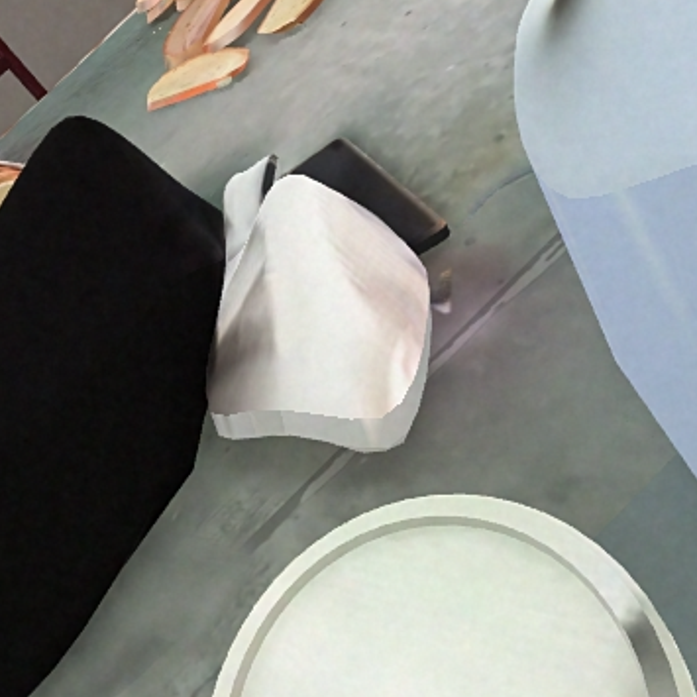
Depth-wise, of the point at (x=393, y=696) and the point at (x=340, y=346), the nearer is the point at (x=393, y=696).
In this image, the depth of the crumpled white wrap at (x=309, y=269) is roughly 40 cm.
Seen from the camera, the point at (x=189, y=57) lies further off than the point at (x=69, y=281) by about 40 cm.
